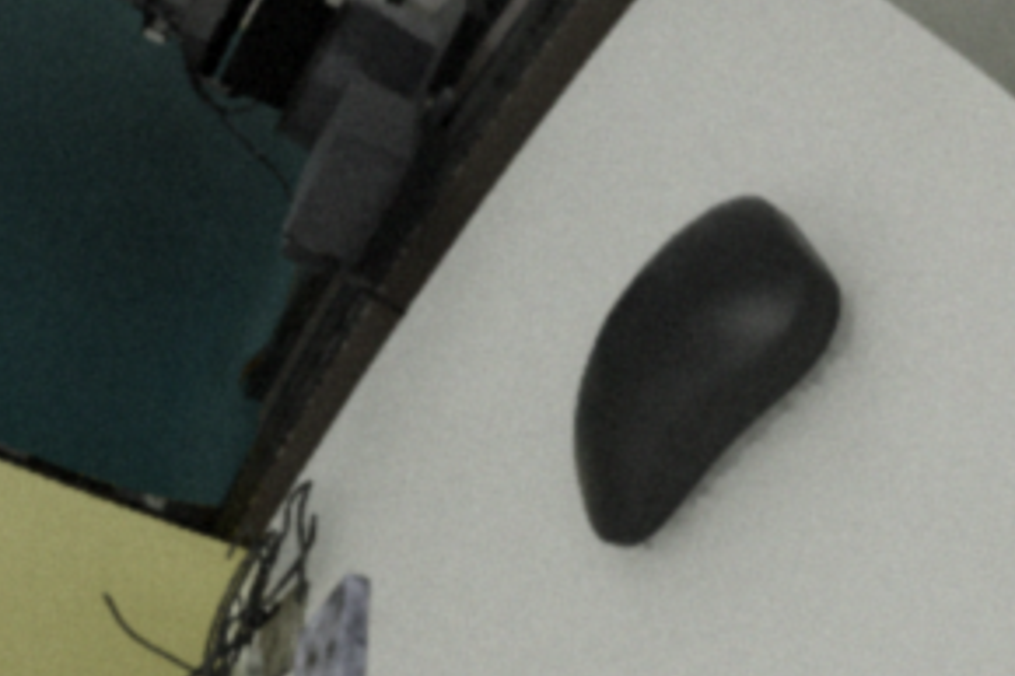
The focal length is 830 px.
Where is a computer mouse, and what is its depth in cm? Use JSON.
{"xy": [712, 348], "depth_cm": 18.8}
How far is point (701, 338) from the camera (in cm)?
19.0
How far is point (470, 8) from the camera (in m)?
0.52
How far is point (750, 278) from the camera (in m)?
0.19
